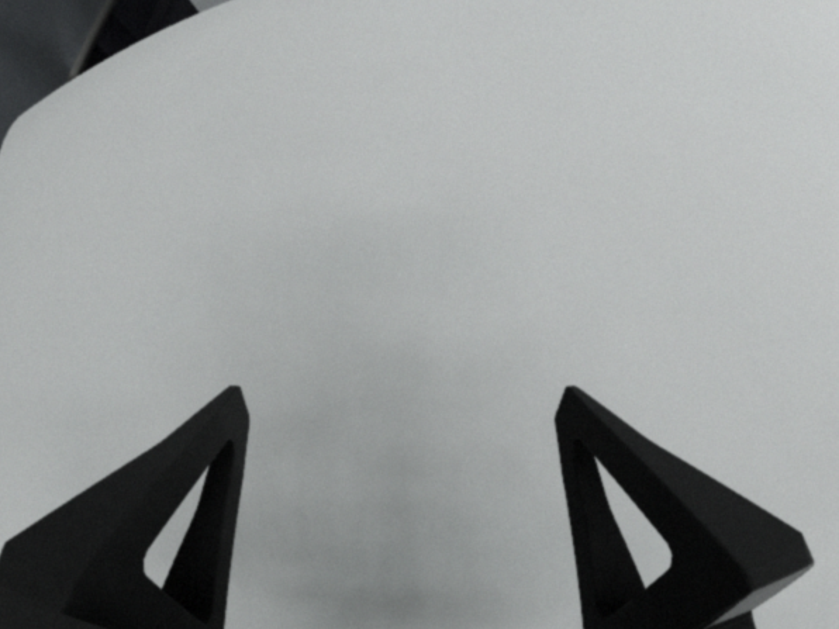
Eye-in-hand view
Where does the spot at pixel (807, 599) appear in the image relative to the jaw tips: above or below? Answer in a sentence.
In the image, the spot at pixel (807, 599) is below the jaw tips.
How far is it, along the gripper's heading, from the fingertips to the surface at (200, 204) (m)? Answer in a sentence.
For the fingertips to be even with the surface at (200, 204), the arm must advance 0.188 m.
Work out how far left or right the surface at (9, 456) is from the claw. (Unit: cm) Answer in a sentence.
The lateral shift required before the jaws line up with the surface at (9, 456) is 35.0 cm left.
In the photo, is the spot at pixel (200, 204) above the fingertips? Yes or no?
Yes.
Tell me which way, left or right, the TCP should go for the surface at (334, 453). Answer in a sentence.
From the hand's current position, the surface at (334, 453) is to the left.
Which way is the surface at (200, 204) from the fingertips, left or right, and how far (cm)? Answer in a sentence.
Relative to the jaws, the side-to-side position of the surface at (200, 204) is 13.3 cm left.
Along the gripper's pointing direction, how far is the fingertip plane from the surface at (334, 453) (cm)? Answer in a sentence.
The forward offset of the surface at (334, 453) from the gripper's fingertips along the approach axis is 5.7 cm.
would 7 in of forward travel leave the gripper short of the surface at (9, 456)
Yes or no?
No.
